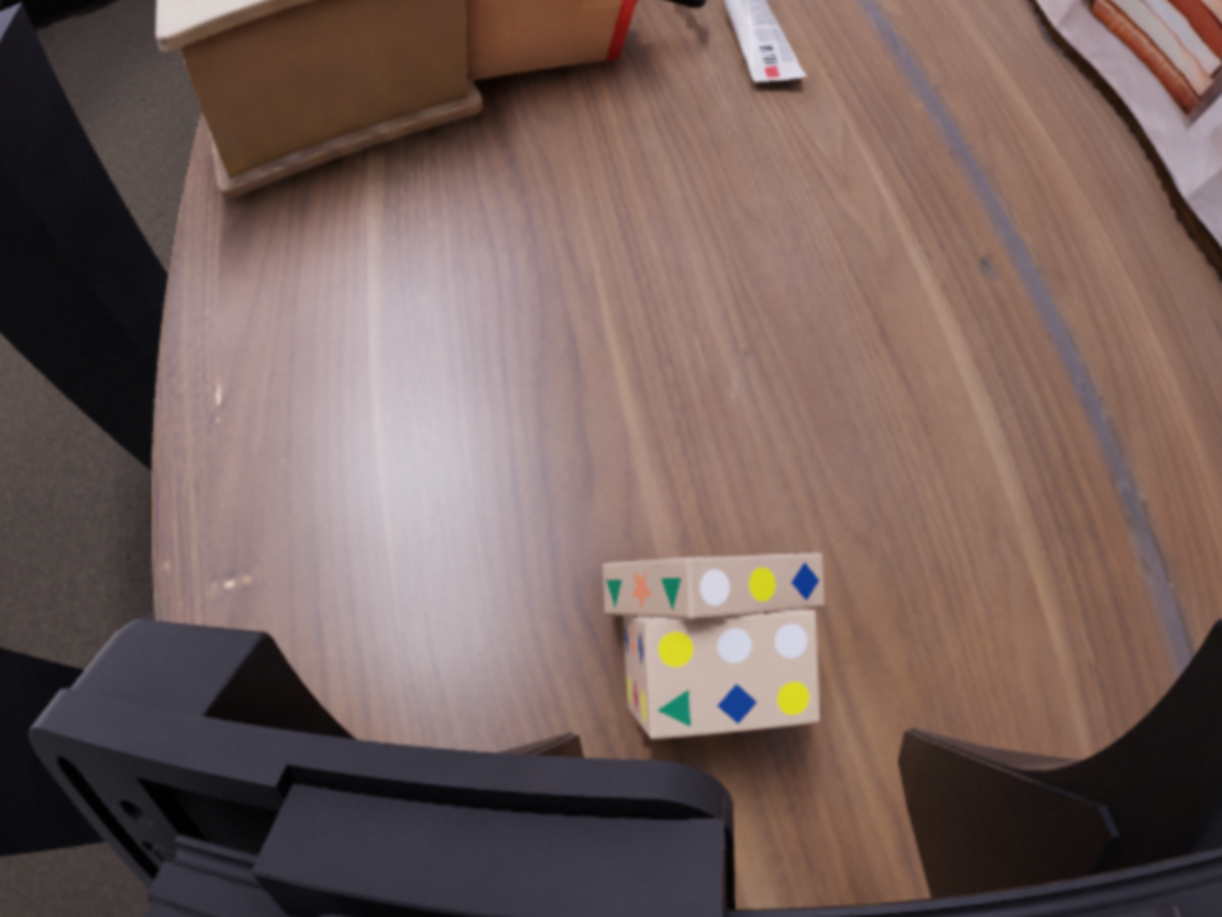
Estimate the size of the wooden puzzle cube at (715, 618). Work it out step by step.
Actual size ≈ 5.6 cm
Opposite edges: (712, 556), (723, 733)
Apparent size = √((723 − 712)² + (733 − 556)²) = 177 px
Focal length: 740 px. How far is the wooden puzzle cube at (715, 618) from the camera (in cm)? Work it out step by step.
Depth = focal length × actual size / apparent size = 740 × 5.6 / 177 = 23.4 cm
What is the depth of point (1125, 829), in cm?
6.4
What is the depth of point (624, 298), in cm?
33.2
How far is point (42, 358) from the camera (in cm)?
55.7
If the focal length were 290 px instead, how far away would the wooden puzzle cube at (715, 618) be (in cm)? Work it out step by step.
Depth = focal length × actual size / apparent size = 290 × 5.6 / 177 = 9.2 cm
